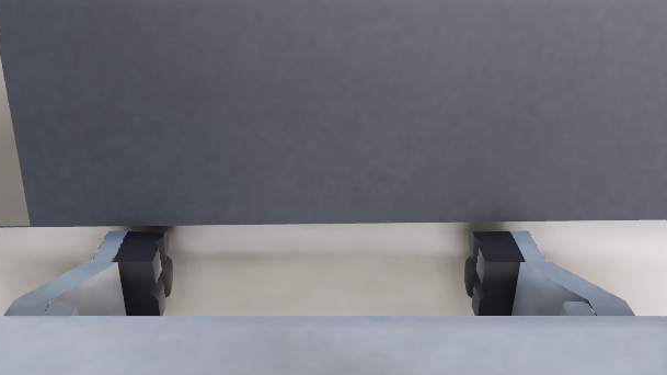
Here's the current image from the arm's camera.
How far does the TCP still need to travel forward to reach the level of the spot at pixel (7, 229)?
0.011 metres
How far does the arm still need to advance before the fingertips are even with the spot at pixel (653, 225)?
0.007 metres
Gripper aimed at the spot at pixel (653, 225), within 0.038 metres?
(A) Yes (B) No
B
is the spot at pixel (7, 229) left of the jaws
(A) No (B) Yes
B
